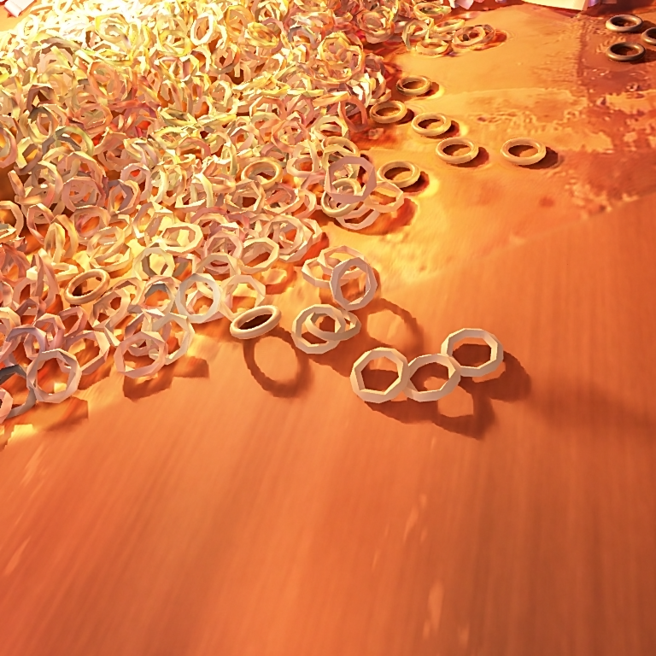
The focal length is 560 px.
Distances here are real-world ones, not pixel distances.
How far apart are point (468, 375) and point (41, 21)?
0.62 m

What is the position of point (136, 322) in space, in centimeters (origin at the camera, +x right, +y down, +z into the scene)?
(-10.8, -0.3, 31.4)

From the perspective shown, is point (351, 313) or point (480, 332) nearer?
point (480, 332)

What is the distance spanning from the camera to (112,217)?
0.39 metres

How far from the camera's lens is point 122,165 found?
417 millimetres

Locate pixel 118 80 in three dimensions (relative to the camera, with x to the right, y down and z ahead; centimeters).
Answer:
(-16.3, -19.2, 43.3)

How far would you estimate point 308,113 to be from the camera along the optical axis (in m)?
0.43

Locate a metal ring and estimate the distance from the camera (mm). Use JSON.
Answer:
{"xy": [625, 16], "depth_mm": 481}

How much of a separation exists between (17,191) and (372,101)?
273 millimetres

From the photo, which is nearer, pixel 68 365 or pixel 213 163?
pixel 68 365

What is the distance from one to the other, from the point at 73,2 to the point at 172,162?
32.2 cm

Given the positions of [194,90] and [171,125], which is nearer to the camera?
[171,125]

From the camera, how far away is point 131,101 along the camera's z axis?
43.1 cm

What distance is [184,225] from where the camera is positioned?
0.36 meters

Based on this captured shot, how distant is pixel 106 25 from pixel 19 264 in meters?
0.24

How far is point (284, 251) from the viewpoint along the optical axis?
0.34 meters

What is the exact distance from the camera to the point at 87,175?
0.39m

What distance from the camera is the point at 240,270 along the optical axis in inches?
13.07
